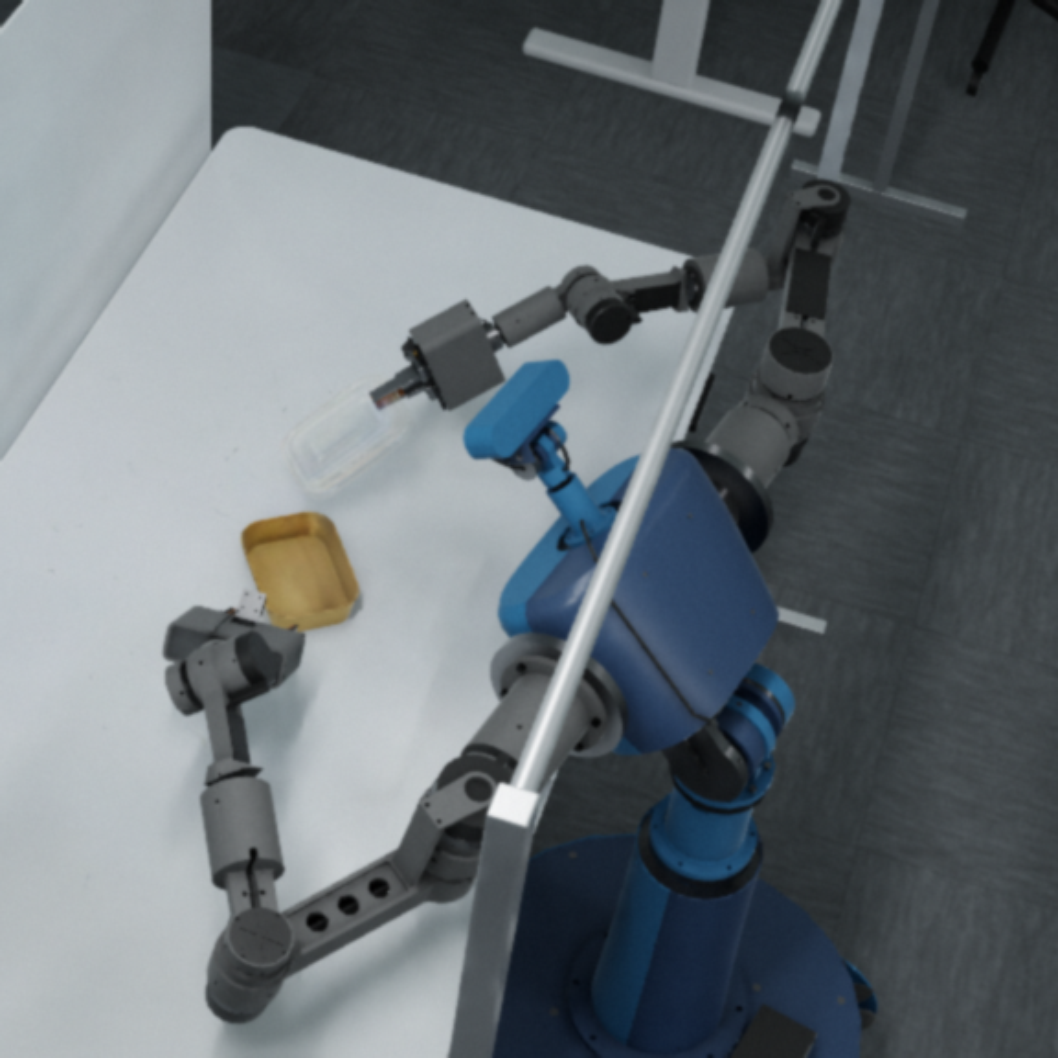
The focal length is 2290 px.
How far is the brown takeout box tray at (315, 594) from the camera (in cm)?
282.0
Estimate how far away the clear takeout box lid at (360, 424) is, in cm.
288.8
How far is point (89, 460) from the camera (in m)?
2.93
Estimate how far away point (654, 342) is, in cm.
324.3
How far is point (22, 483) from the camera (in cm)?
288.2
